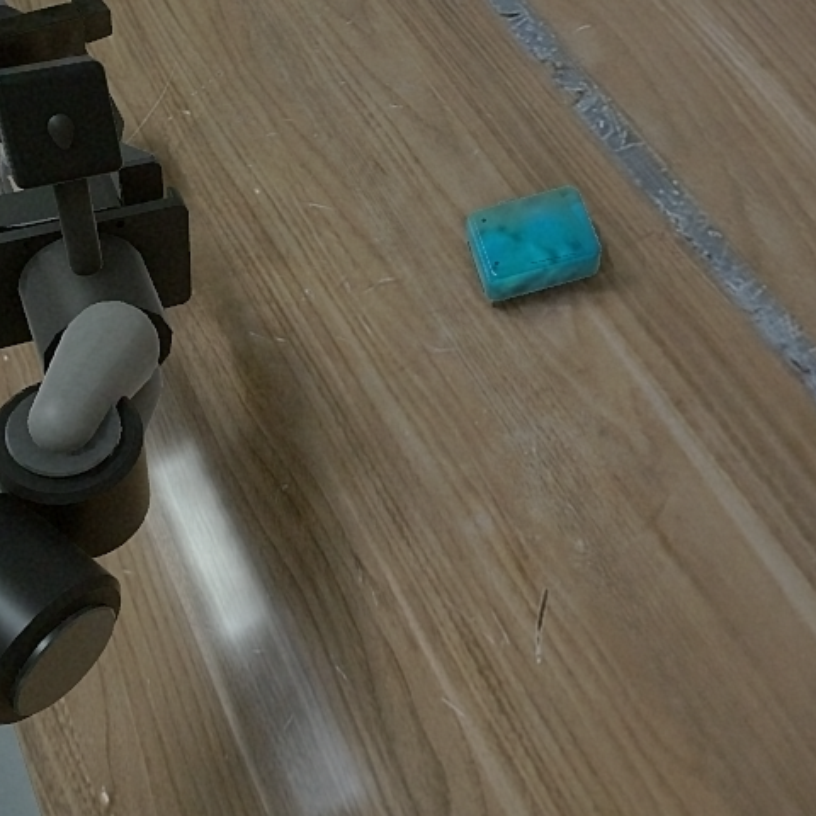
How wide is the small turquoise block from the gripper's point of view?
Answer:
69 millimeters.
